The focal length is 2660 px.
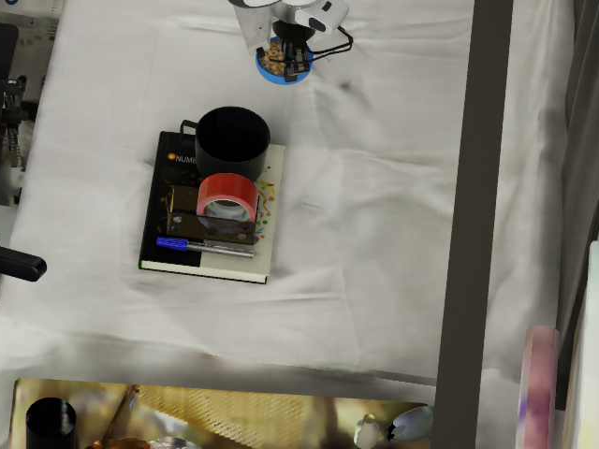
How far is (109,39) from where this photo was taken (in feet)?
15.41

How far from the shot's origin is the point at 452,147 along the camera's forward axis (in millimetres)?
4606

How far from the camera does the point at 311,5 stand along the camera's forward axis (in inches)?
172.32

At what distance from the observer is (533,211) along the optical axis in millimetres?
4384

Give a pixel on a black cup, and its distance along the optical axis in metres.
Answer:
(222,133), 4.519 metres

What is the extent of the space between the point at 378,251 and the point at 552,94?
1.448 ft

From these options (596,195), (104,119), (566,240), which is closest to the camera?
(596,195)

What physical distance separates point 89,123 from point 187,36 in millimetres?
271

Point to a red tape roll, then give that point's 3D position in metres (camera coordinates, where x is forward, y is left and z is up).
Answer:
[236, 188], at (4.329, 0.103, 0.059)

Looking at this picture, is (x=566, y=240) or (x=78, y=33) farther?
(x=78, y=33)

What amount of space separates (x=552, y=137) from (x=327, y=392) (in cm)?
60.0

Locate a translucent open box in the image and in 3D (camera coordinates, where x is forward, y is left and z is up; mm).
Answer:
[220, 228], at (4372, 130, -7)

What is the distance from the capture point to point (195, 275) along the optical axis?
14.376 ft

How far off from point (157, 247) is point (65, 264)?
6.05 inches

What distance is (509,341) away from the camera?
4.27m

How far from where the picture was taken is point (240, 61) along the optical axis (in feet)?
15.39

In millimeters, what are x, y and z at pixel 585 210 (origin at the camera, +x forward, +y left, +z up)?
(4108, -442, 21)

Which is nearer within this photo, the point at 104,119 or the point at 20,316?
the point at 20,316

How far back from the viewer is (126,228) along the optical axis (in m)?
4.43

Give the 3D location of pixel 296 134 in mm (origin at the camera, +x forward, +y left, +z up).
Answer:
(4595, 6, 156)

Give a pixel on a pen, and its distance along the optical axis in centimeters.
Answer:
(182,242), 436.6 centimeters
